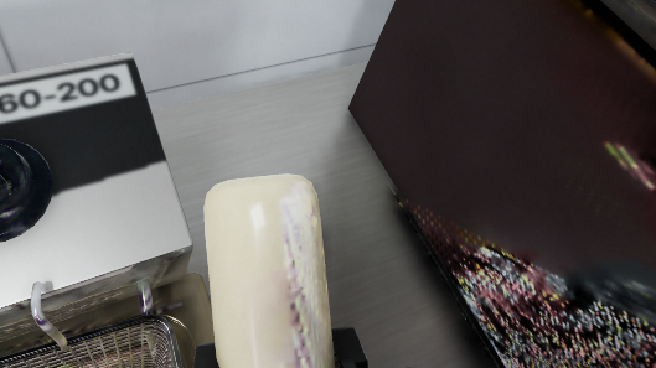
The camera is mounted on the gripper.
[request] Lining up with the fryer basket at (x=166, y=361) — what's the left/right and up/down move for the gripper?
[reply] The end effector points straight at the fryer basket after shifting 5.8 centimetres left and 10.2 centimetres down.
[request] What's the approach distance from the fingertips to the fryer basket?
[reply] The gripper's remaining advance to be level with the fryer basket is 11.4 centimetres.
